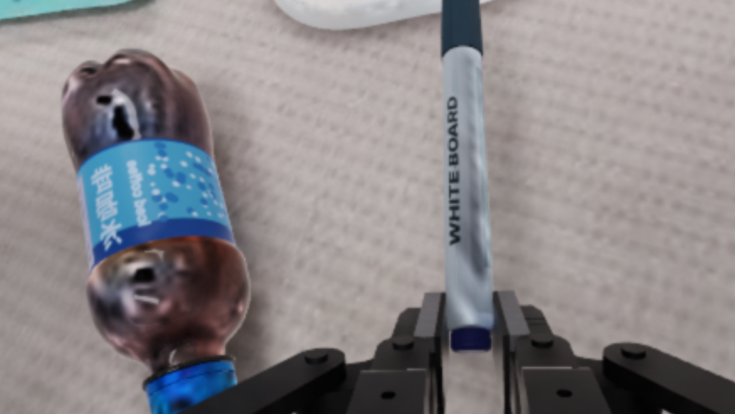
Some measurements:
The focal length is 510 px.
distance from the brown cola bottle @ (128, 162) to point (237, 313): 2.7 inches
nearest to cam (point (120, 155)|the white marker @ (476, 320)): The white marker @ (476, 320)
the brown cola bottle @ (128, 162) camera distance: 8.0 inches
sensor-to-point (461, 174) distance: 6.2 inches
